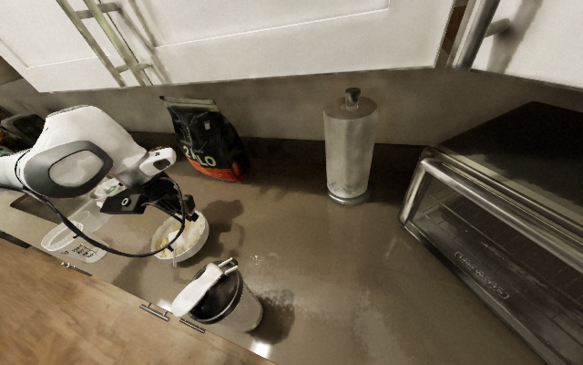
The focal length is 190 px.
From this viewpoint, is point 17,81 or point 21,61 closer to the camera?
point 21,61

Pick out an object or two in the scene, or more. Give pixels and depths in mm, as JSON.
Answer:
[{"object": "paper towel roll", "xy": [357, 118], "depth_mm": 430}, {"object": "shaker bottle", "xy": [249, 302], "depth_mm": 377}]

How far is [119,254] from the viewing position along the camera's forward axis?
40.1 cm

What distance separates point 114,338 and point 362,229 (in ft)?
6.04

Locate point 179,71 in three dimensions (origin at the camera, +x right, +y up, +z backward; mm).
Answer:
(-195, 193, -337)

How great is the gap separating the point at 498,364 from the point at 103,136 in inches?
33.16

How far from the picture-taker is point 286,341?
16.34 inches

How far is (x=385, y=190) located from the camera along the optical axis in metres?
0.65

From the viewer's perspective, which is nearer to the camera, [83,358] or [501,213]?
[501,213]

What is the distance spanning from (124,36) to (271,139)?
0.53m

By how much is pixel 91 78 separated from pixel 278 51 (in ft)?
1.49

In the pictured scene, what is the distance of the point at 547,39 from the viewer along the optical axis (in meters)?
0.15

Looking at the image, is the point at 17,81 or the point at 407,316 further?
the point at 17,81

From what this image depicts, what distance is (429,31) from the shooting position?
0.666 feet

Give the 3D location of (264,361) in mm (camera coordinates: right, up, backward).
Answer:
(-154, -1023, -1103)

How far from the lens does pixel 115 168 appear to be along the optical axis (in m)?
0.40

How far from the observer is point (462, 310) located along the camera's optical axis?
40.3 cm

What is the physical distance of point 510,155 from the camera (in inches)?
12.61
